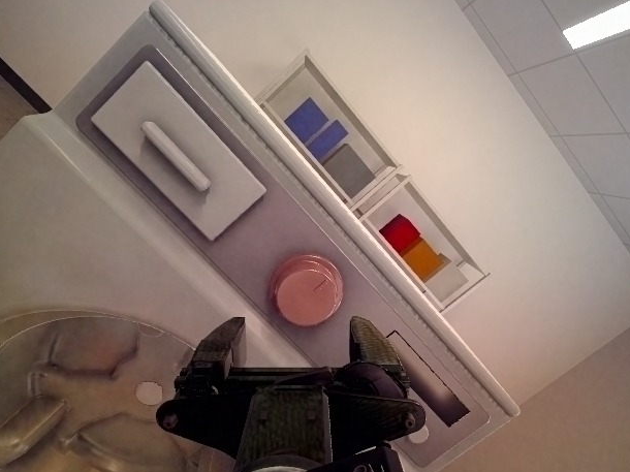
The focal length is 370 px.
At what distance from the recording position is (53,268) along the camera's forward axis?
22.7 cm

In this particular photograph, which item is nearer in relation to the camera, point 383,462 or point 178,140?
point 383,462

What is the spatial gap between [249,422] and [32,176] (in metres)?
0.196

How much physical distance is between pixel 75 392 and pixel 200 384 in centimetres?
29.8

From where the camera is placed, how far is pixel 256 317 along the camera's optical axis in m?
0.256

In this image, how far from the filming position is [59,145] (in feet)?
0.702

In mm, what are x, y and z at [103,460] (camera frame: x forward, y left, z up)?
(389, 223, -237)

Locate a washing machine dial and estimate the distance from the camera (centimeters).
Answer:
[305,293], 23.2 centimeters

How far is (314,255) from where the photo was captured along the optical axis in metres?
0.240

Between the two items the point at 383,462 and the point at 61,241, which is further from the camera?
the point at 61,241

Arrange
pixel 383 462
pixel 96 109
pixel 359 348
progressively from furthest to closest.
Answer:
pixel 96 109, pixel 359 348, pixel 383 462

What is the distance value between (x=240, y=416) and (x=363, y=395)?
0.047 meters

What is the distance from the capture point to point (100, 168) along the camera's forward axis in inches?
8.94

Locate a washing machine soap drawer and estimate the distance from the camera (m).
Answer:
[175,143], 0.222 m

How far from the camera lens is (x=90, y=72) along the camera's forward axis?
0.219 m

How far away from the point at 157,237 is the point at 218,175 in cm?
5.4

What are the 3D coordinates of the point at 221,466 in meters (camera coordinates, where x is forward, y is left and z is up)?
(0.361, 0.092, -0.226)

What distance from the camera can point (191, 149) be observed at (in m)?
0.224

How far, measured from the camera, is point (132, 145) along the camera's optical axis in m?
0.222
